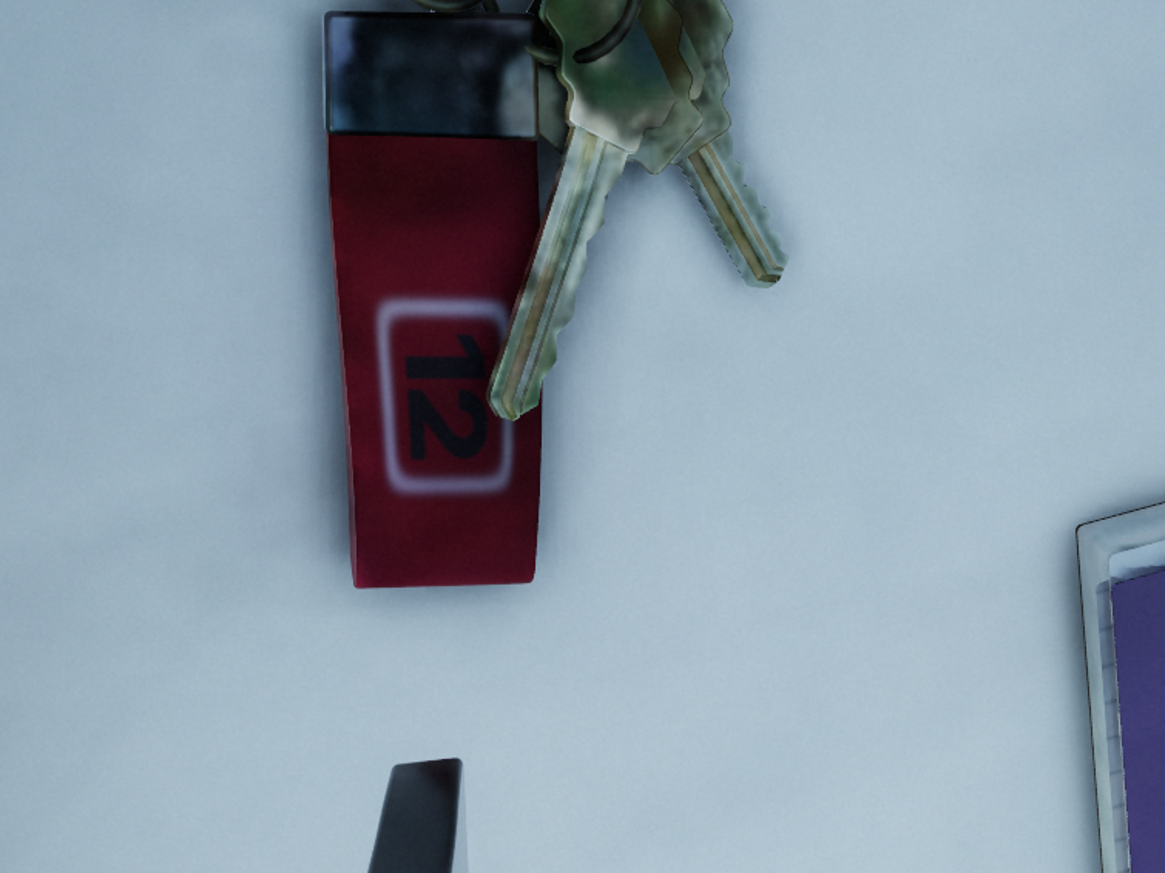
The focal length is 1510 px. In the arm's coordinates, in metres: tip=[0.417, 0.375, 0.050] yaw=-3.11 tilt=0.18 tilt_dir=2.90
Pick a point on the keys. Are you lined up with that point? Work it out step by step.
Keys: at (451, 87)
Going straight down, the gripper lands at: (663, 531)
Error right in the image ≈ -0.032 m
Error up in the image ≈ 0.070 m
Image right, in the arm's axes = (cos(yaw), sin(yaw)) = (cos(-3.11), sin(-3.11)) = (-1.000, -0.032)
Image up, in the arm's axes = (-sin(yaw), cos(yaw)) = (0.032, -1.000)
Move = error right × image right + error up × image up = -0.032 × (-1.000, -0.032) + 0.070 × (0.032, -1.000) = (0.034, -0.069) m
Target = tip + move = (0.417, 0.375) + (0.034, -0.069) = (0.451, 0.306) m
Distance to move = √(0.034² + (-0.069)²) = 0.077 m
Lined up (within 0.02 m)? 0.077 ≥ 0.02, so no
